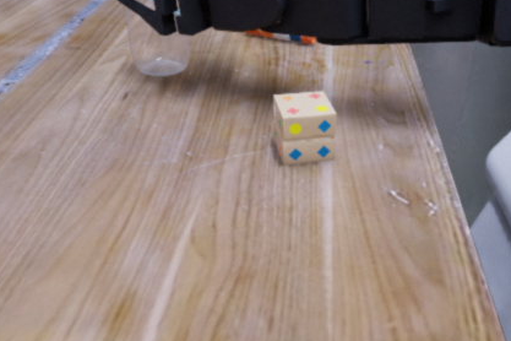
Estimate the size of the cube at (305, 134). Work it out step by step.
True span ≈ 6.4 cm
Edges: (303, 93), (308, 163)
Span in pixels = √((308 − 303)² + (163 − 93)²) = 70 px
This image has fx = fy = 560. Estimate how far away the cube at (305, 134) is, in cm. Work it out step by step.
Depth = focal length × true span / span in pixels = 560 × 6.4 / 70 = 51.2 cm
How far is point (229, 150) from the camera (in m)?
0.523
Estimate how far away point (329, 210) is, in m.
0.452
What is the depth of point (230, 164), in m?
0.502
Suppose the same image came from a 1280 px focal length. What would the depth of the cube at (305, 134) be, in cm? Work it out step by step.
Depth = focal length × true span / span in pixels = 1280 × 6.4 / 70 = 117.0 cm
